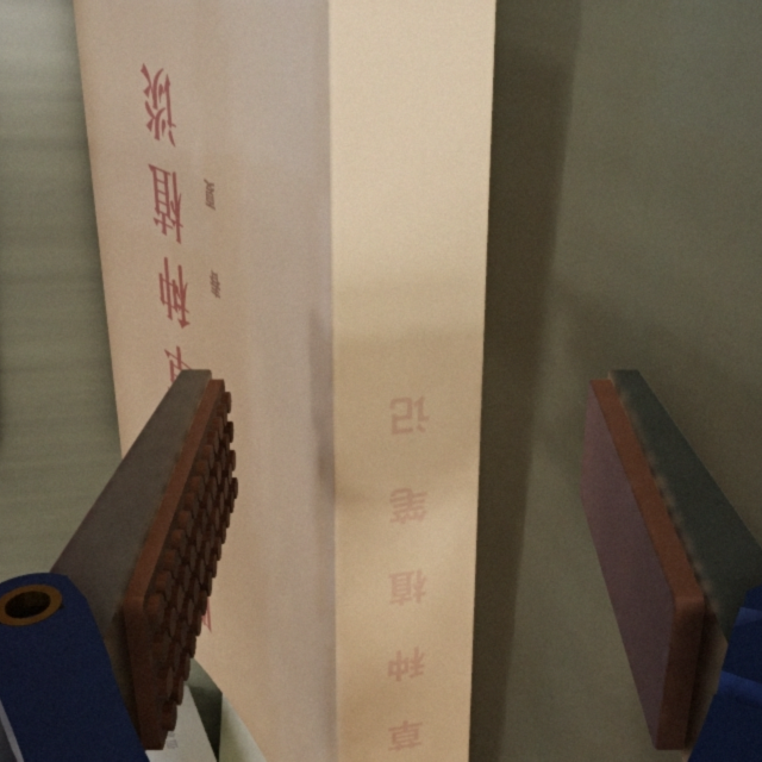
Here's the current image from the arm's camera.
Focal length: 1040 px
Q: Based on the wrist camera image, which vertical direction must the end effector shift to point directly at the spot at 588,20? Direction: up.
Test item: indicate whether the spot at 588,20 is located left or right of the gripper. Right, as far as I can tell.
What tool-frame translation puts the tip on the spot at 367,492, in cm? 0.7 centimeters left, 2.1 centimeters down and 1.6 centimeters forward to reach the spot at 367,492.
Project the fingertip-to-spot at 588,20 vector onto the approach axis: how long is it, in cm? Still 5.8 centimeters.
